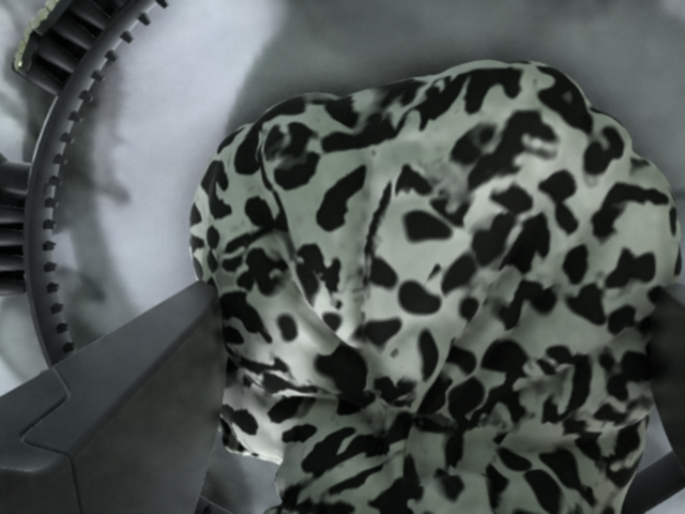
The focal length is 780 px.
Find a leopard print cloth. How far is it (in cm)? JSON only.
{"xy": [506, 237], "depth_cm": 9.7}
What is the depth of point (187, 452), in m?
0.092
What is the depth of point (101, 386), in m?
0.075
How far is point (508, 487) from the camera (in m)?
0.098
